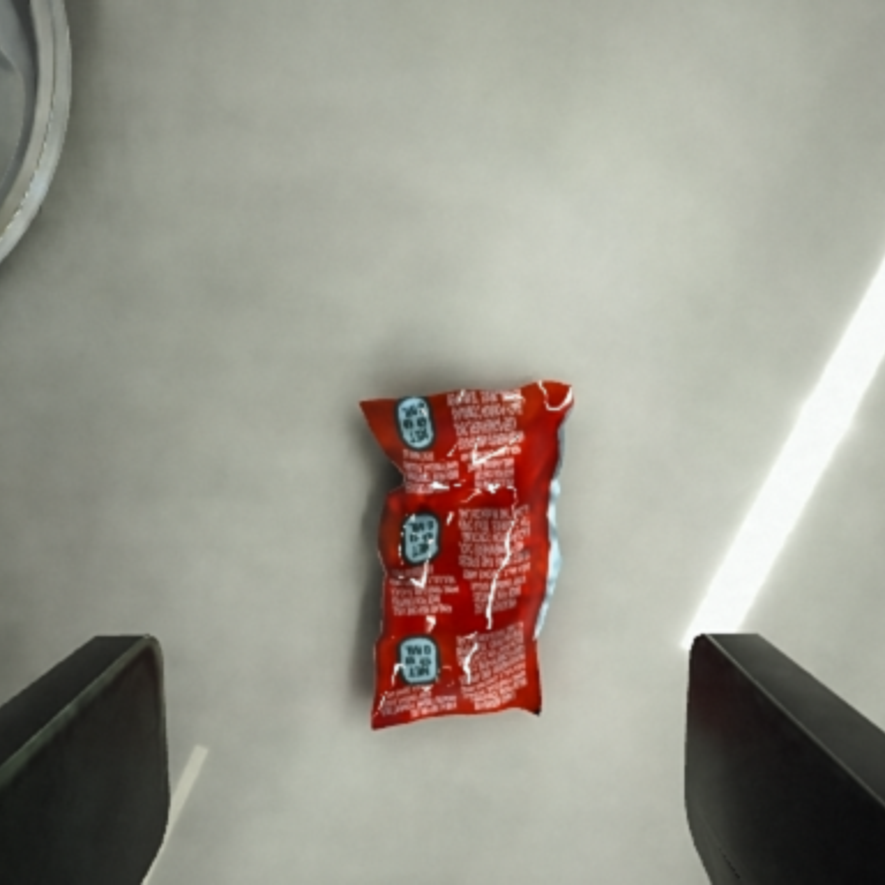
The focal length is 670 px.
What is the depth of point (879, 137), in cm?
12.1
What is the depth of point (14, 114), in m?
0.118
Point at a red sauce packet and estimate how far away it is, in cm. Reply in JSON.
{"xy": [469, 614], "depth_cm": 12.3}
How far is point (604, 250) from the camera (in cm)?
12.4
